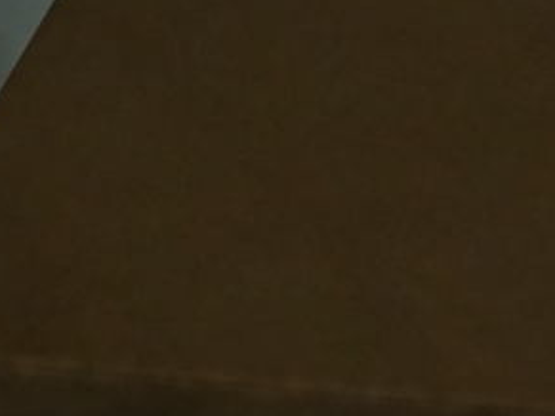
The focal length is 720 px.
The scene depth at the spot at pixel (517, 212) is 3.1 inches.
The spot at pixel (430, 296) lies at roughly 2.9 inches from the camera.
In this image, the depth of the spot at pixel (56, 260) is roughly 3.2 inches.
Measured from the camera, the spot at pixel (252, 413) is 2.9 inches away.
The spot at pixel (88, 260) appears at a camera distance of 3.2 inches.
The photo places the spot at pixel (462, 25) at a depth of 4.0 inches.
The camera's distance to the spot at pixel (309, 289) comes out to 3.0 inches.
